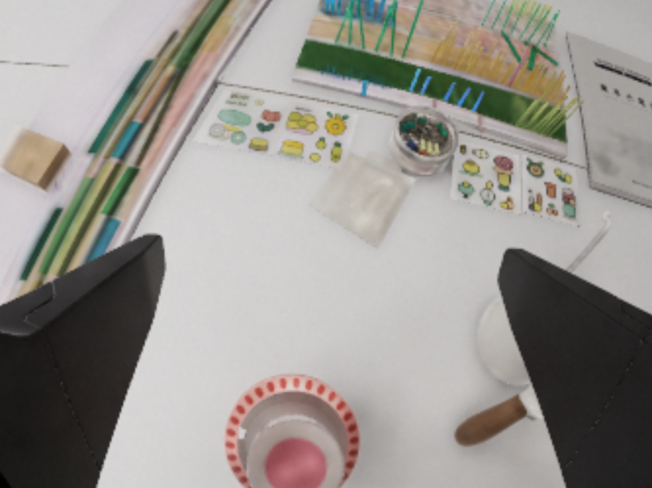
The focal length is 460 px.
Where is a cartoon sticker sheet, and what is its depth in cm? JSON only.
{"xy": [312, 132], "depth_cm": 43.0}
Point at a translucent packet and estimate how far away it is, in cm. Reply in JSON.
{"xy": [371, 187], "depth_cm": 40.6}
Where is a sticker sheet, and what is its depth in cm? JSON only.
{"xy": [551, 183], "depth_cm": 41.9}
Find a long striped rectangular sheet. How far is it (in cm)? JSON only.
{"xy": [145, 75], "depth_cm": 44.0}
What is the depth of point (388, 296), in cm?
37.9
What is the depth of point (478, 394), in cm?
35.0
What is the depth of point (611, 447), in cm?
6.6
